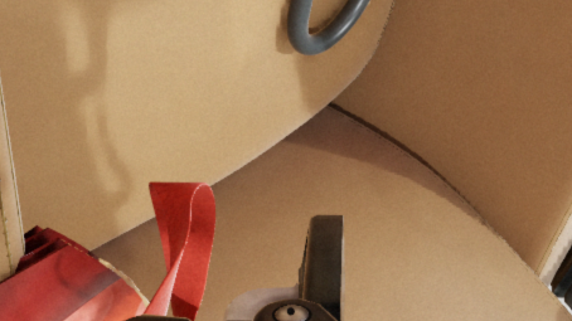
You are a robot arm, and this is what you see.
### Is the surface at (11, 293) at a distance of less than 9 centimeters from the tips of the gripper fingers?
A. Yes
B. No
B

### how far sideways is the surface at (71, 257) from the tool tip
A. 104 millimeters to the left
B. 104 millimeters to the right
A

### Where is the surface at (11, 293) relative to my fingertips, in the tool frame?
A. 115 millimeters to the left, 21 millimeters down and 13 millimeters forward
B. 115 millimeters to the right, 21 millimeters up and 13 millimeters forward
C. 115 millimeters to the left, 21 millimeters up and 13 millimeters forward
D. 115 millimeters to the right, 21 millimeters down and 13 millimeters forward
A

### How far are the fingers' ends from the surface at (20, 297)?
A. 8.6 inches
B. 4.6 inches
B

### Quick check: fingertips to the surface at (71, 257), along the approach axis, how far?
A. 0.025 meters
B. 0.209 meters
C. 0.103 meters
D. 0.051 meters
A

